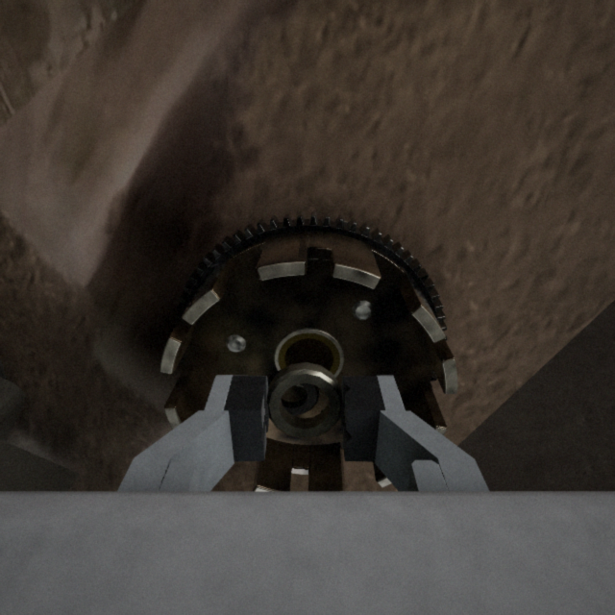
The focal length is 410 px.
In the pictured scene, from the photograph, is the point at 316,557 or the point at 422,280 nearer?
the point at 316,557

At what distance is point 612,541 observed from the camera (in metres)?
0.063

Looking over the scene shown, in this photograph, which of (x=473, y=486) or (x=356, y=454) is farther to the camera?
(x=356, y=454)

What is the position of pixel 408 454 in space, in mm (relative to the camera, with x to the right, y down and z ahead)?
(24, 34, 96)

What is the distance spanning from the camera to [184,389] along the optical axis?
0.161 m

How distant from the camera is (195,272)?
0.556 ft

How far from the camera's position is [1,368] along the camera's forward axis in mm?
241

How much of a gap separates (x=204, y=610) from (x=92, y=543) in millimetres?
21

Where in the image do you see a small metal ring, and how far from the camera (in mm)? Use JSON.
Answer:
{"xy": [311, 424], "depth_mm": 125}

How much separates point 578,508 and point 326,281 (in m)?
0.106

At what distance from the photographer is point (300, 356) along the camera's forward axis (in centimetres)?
19.2

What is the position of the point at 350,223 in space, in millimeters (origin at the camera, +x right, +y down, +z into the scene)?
(16, -32, 158)

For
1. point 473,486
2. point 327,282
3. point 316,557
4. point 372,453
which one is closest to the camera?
point 316,557

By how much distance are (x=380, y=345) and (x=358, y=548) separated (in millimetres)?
112

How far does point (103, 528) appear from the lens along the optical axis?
64mm

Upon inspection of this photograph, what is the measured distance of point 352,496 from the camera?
0.071 m

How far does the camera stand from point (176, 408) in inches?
5.99

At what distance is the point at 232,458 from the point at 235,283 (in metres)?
0.070
